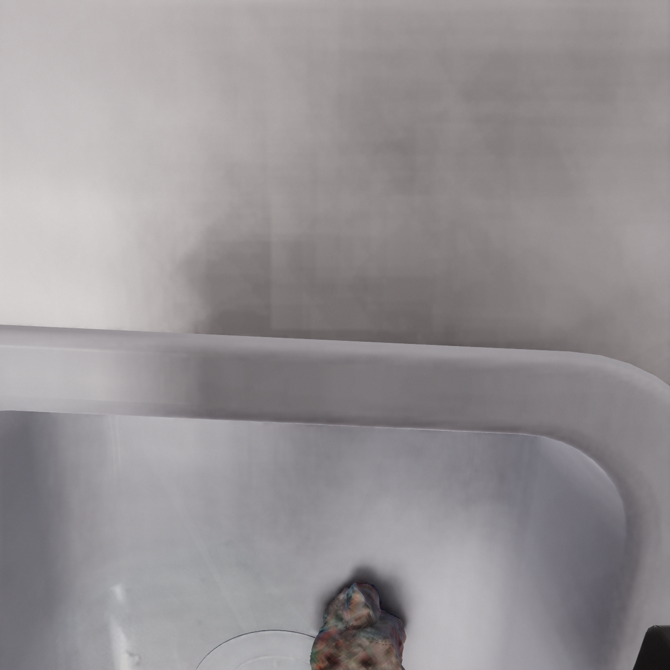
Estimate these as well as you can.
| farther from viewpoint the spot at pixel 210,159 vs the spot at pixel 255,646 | spot at pixel 255,646 |
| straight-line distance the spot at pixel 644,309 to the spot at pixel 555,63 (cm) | 4.5 |
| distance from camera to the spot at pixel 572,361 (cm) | 10.8 |
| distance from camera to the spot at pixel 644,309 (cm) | 10.8 |
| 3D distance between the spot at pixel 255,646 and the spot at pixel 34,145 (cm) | 17.6 |
